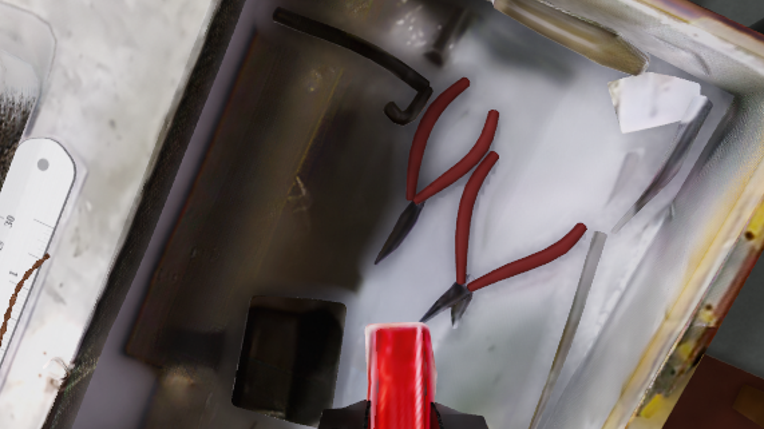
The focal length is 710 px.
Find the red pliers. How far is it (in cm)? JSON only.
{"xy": [472, 158], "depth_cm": 46.9}
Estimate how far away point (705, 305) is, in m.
0.399
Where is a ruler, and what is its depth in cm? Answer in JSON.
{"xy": [32, 198], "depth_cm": 26.5}
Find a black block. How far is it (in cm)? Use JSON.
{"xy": [293, 392], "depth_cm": 48.2}
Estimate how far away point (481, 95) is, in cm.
47.4
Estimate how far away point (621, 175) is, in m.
0.477
